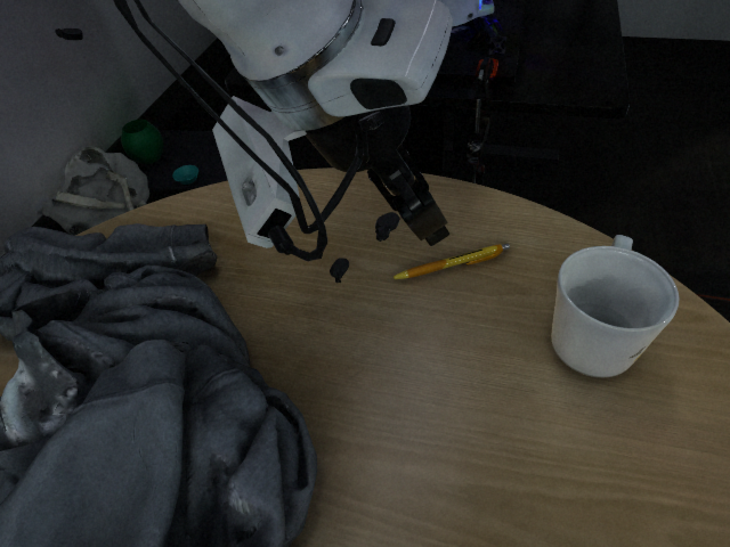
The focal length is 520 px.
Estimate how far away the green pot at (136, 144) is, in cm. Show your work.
Real size ≈ 17.2 cm
Opposite edges: (142, 119), (142, 163)
Apparent size = 163 − 119 = 44 px
Depth = focal length × real size ÷ apparent size = 520 × 17.2 ÷ 44 = 203.3 cm
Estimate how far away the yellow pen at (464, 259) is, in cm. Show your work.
Real size ≈ 13.8 cm
Opposite edges: (394, 279), (509, 247)
Apparent size = √((509 − 394)² + (279 − 247)²) = 119 px
Depth = focal length × real size ÷ apparent size = 520 × 13.8 ÷ 119 = 60.3 cm
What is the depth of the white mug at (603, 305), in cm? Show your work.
Real size ≈ 11.6 cm
Opposite edges: (557, 354), (649, 258)
Apparent size = √((649 − 557)² + (354 − 258)²) = 133 px
Depth = focal length × real size ÷ apparent size = 520 × 11.6 ÷ 133 = 45.4 cm
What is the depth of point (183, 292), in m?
0.492
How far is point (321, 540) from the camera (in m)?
0.404
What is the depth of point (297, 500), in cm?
38.8
